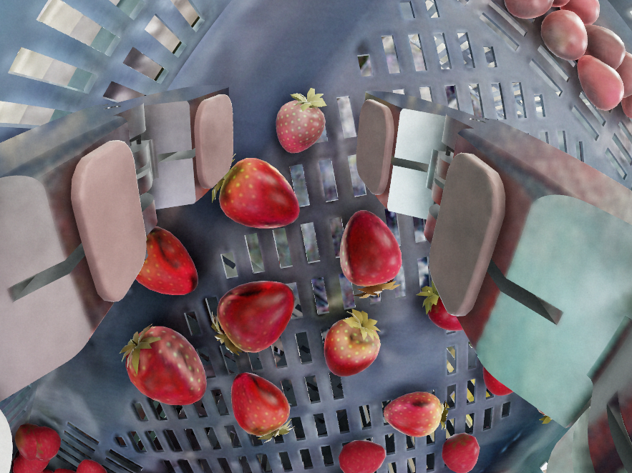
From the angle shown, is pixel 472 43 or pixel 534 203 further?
pixel 472 43

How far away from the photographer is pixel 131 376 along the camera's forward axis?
0.519ft

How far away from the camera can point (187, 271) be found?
165 mm

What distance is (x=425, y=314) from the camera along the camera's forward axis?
0.20 m

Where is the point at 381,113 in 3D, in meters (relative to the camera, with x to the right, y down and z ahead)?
(0.021, -0.038, 0.107)

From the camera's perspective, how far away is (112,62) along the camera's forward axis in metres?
0.10

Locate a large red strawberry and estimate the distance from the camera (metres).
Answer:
(174, 367), 0.157 metres

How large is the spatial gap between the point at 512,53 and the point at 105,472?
39.0 cm

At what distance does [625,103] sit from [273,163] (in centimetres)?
22.6

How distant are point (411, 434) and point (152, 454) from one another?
17.8 cm

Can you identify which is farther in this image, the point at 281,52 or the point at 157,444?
the point at 157,444

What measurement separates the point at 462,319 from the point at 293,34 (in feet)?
0.50

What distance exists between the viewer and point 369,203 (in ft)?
0.60

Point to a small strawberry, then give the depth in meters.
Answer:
(296,124), 0.149 meters

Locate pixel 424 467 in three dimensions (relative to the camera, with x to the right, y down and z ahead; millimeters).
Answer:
(82, 168, 220)

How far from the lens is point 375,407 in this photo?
0.21 m

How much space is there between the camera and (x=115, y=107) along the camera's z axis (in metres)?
0.08

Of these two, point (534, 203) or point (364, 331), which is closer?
point (534, 203)

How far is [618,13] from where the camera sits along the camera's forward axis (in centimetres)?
15.7
